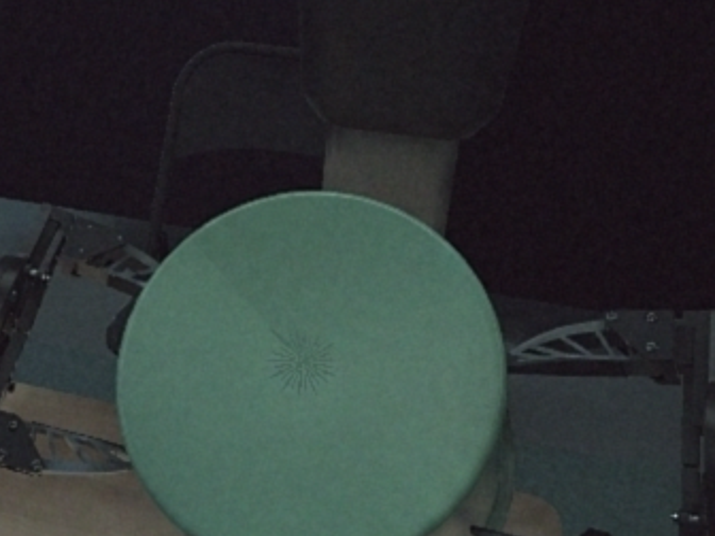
Operator: What's farther from the viewpoint: the green waste bin at column 320, row 488 or the spot at column 275, row 175?
Robot: spot at column 275, row 175
Operator: Is the spot at column 79, row 296 at less than 380 cm from the camera?
Robot: yes
Operator: I'd like the distance from the camera to the spot at column 230, row 45. (Unit: centimeters) Digits only.
Robot: 126.6
Operator: Please compute the straight-line distance between the spot at column 196, row 149 and the green waste bin at column 320, row 488. (Unit: centimeters) Digits only.
Robot: 104.7
Operator: How far does the spot at column 360, row 45 lie from the point of view of this shot? (Unit: centimeters) Digits only.
Robot: 53.4
Operator: In this picture, how far from the camera is the spot at column 196, row 149? (Unit: centimeters) Digits only.
Robot: 128.3
Operator: Give the depth of the spot at column 241, row 294 relative to the camera. (Unit: centimeters) Digits only.
Robot: 34.3
